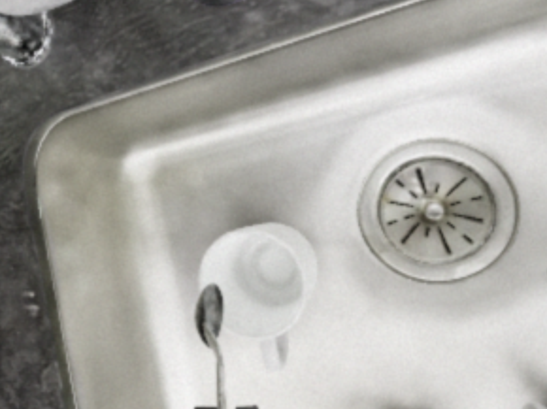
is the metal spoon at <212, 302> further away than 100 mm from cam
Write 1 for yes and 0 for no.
1
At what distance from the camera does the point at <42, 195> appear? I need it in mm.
326 mm
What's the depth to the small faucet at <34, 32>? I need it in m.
0.289 m
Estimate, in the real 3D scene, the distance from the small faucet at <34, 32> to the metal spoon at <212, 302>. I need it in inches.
8.2 in
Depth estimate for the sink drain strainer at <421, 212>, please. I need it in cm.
43.1 cm
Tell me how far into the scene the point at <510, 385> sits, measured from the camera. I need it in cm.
40.0 cm
